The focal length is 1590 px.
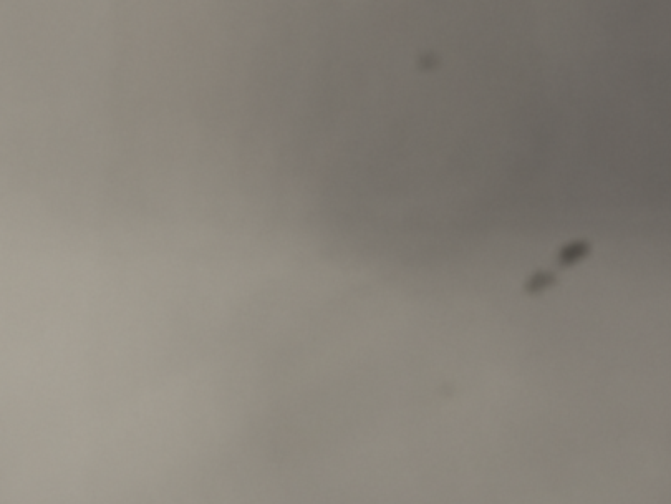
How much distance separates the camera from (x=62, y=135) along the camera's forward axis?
0.124m

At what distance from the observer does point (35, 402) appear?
0.420 feet

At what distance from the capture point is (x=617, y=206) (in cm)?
12.3

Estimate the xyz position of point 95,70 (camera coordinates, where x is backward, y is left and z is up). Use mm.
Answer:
(-122, 18, 14)

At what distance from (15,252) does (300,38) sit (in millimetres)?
28

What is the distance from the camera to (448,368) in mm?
126

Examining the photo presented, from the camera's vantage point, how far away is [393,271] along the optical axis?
0.409 ft

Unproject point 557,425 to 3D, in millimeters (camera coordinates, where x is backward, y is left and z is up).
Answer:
(-126, -18, -14)

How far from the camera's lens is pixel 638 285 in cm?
12.4

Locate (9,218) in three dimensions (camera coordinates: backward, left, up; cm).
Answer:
(-12.5, 2.6, 0.3)

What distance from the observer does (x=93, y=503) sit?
5.10 inches

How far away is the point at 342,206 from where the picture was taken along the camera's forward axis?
12.4 cm

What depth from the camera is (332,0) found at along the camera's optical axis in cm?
12.1
